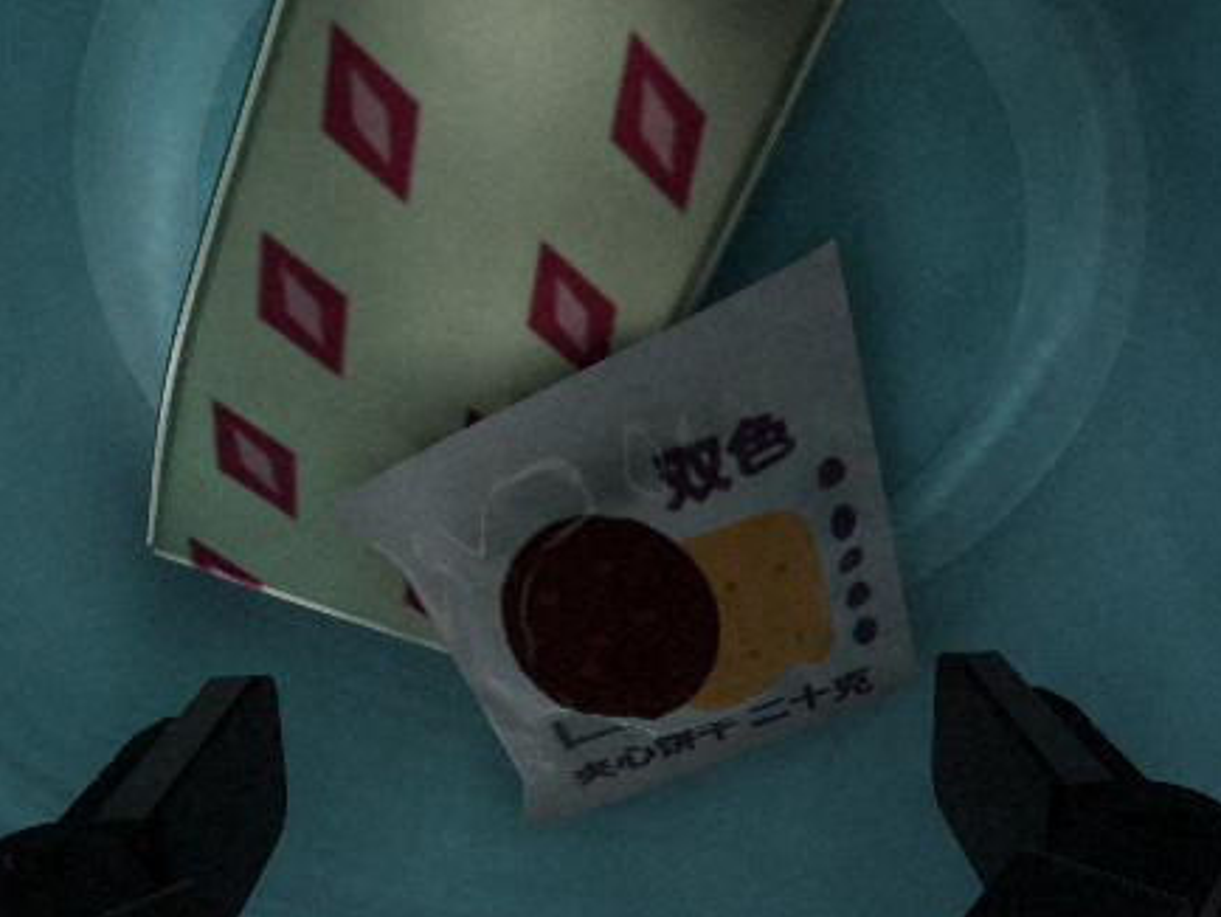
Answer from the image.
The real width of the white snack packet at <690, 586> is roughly 7.9 cm.
